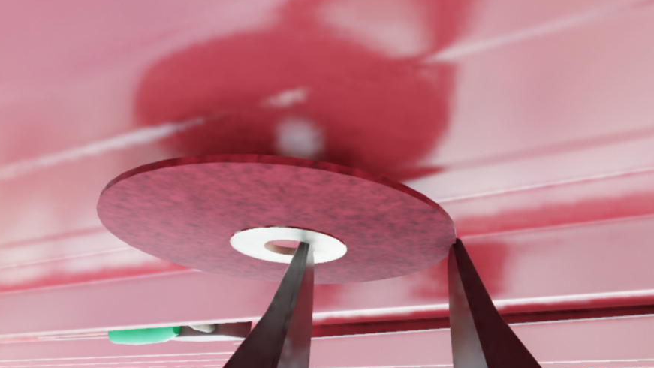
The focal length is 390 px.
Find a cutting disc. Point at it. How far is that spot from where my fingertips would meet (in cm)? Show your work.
Where the fingertips would meet: at (384, 251), depth ~ 12.7 cm
Cutting disc: at (363, 242), depth ~ 12.1 cm
Forward = object depth - fingertip depth = 12.1 - 12.7 = -0.6 cm
Right of the fingertips ~ -0.7 cm
Down from the fingertips ~ -0.3 cm
Straight-line distance = sqrt(forward**2 + right**2 + down**2) = sqrt((-0.6)**2 + (-0.7)**2 + (-0.3)**2) = 1.0 cm
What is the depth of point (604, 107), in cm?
9.7
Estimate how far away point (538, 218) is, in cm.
16.3
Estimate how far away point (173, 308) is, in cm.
25.0
